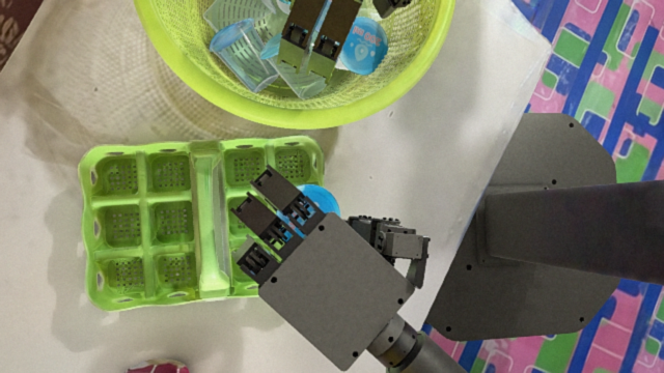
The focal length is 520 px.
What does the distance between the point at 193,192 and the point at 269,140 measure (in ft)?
0.375

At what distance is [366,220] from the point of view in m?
0.540

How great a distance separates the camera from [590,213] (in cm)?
81.5

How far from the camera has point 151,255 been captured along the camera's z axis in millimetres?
652

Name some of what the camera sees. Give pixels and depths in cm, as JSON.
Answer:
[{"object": "green plastic caddy", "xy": [102, 259], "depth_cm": 64.1}, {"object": "blue lidded water cup", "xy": [236, 52], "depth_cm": 65.9}]

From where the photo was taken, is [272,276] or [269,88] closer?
[272,276]

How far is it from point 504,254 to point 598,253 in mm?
300

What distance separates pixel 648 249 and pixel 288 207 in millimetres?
525

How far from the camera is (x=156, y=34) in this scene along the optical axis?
21.38 inches

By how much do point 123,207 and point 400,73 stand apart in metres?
0.394

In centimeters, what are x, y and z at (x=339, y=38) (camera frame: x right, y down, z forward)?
(0.7, -13.3, 47.0)

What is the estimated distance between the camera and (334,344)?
0.441m

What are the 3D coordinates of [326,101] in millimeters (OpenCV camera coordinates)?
(-7, -108, 658)

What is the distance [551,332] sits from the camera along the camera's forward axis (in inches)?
47.26

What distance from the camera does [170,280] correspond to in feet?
2.259

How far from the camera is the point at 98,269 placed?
0.646 m

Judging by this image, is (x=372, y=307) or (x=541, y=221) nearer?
(x=372, y=307)

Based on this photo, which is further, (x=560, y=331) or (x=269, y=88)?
(x=560, y=331)
